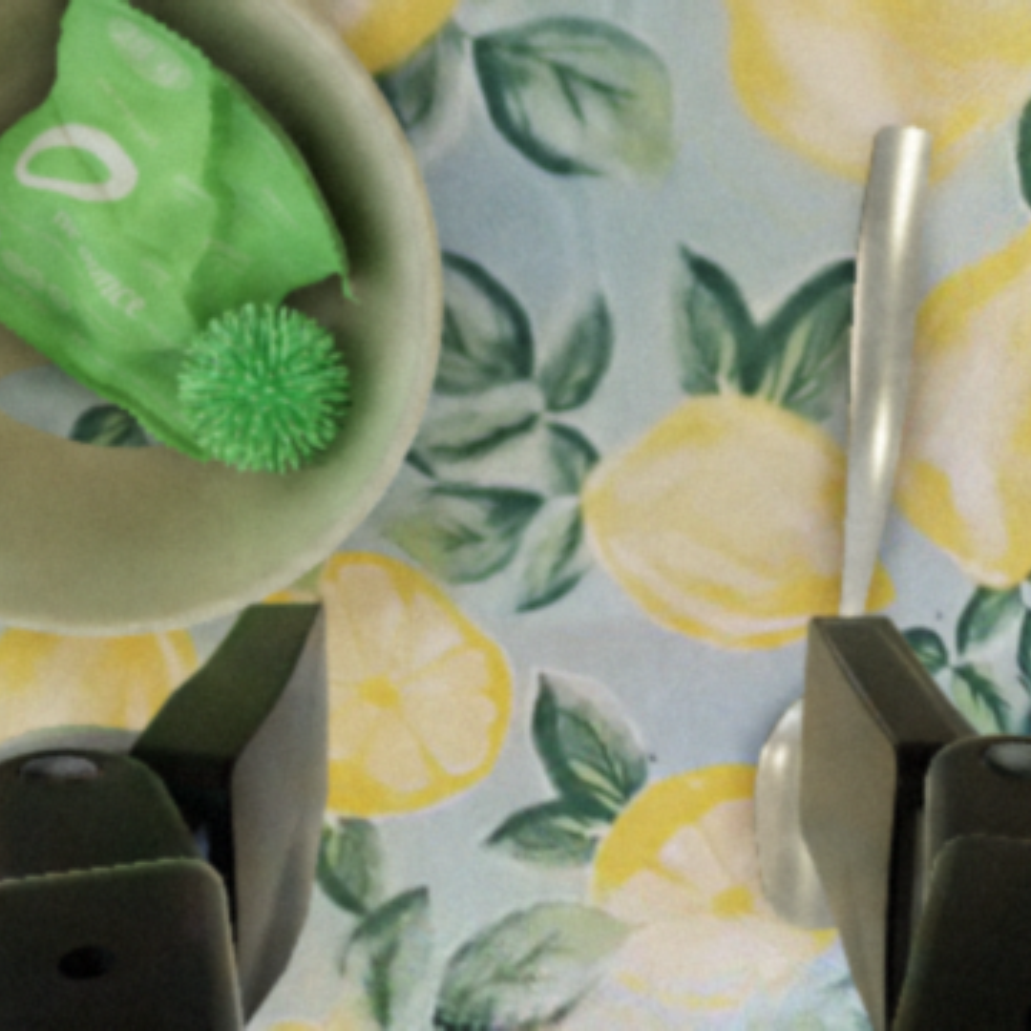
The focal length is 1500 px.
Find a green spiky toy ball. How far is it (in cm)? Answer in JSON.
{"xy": [262, 362], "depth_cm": 31.8}
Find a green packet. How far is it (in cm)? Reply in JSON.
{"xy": [150, 184], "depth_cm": 32.1}
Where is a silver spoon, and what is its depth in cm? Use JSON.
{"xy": [900, 227], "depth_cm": 36.4}
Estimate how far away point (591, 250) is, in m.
0.366
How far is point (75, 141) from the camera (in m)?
0.321
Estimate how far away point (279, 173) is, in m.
0.327
